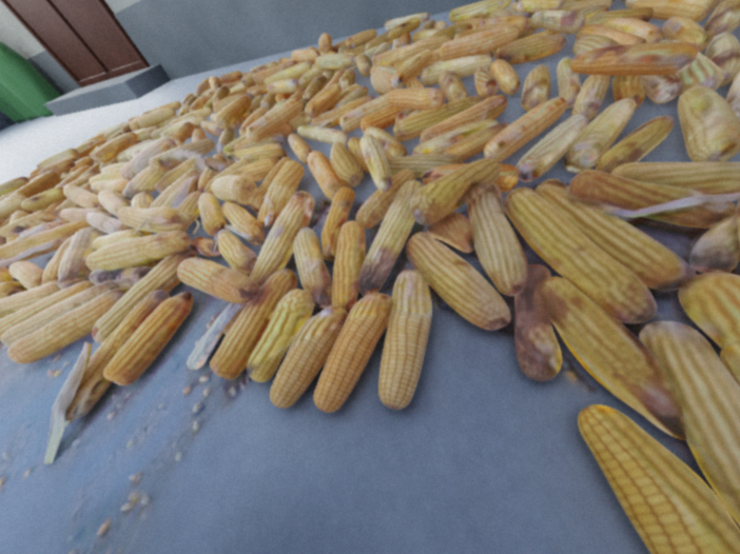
Depth estimate for the long ear at 581,253, please.
Answer: ~293mm.
How far is pixel 635,206 from me, looking through this camera?
Answer: ~320mm.
Depth of pixel 392,378 from the viewer?
Answer: ~254mm.
